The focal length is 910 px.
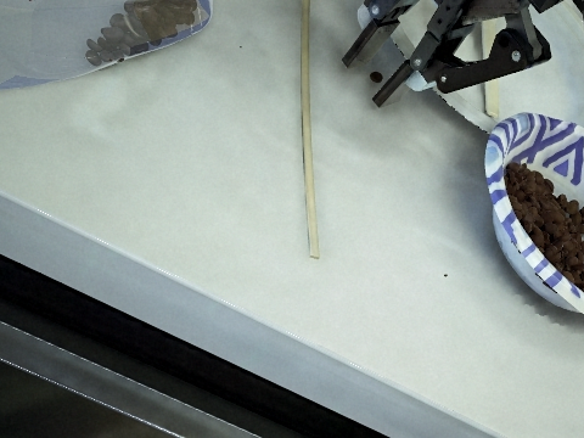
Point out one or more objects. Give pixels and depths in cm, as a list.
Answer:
- wooden stir stick (307, 159): 49.2 cm

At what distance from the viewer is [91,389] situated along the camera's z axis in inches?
16.42

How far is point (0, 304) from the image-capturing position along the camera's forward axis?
16.72 inches

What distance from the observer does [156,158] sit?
0.443 m

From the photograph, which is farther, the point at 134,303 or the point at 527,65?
the point at 527,65

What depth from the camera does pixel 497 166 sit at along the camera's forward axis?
50.8cm

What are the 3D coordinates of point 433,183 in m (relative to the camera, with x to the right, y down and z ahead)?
(0.084, -0.021, 0.541)

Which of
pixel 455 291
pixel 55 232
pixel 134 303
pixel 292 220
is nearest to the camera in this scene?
pixel 55 232

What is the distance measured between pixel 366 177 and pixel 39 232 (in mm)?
191

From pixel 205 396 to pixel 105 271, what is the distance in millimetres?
84

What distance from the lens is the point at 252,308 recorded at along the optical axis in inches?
16.57

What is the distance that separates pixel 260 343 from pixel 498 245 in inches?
7.04

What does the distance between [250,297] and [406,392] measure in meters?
0.090

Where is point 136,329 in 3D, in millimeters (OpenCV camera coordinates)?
(-76, 54, 449)

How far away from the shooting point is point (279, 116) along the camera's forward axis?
505mm

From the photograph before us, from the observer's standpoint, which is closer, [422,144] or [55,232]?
[55,232]

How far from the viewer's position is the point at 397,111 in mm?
563

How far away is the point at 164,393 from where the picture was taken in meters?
0.441
